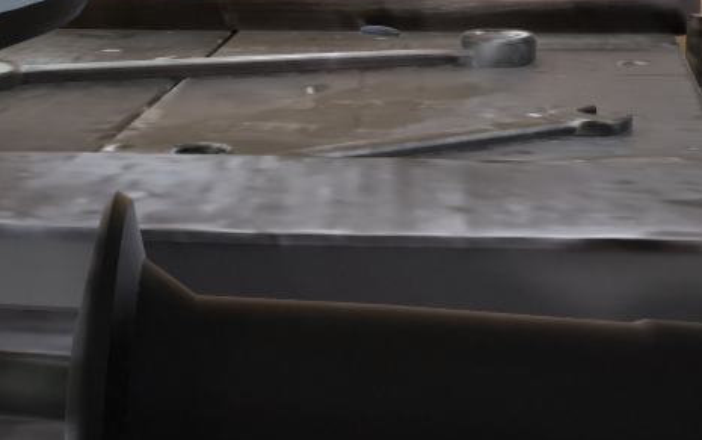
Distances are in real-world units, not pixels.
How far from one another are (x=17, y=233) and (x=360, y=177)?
8.5cm

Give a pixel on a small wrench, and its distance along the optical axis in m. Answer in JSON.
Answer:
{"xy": [424, 142], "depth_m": 0.512}

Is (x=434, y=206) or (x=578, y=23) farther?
(x=578, y=23)

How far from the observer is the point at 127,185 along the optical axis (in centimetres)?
38.9

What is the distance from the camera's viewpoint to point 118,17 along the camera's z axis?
2.538 ft

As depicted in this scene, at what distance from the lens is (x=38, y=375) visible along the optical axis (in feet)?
0.758

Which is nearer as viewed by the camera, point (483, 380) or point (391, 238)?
point (483, 380)

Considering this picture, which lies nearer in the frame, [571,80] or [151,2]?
[571,80]

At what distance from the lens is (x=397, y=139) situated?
1.684ft

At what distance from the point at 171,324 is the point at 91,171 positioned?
18.3cm

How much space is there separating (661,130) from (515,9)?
219 mm

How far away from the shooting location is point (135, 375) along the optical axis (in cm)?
21.8

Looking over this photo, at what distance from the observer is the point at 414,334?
23.0cm

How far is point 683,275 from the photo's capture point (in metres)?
0.344

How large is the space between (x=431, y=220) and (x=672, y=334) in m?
0.129

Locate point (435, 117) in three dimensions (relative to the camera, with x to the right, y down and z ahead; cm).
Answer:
(3.0, -3.6, 57.2)

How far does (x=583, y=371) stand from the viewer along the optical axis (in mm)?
229

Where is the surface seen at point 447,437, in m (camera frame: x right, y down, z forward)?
(0.013, 0.030, 0.224)

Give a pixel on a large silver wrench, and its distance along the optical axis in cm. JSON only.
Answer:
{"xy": [504, 50], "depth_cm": 66.3}
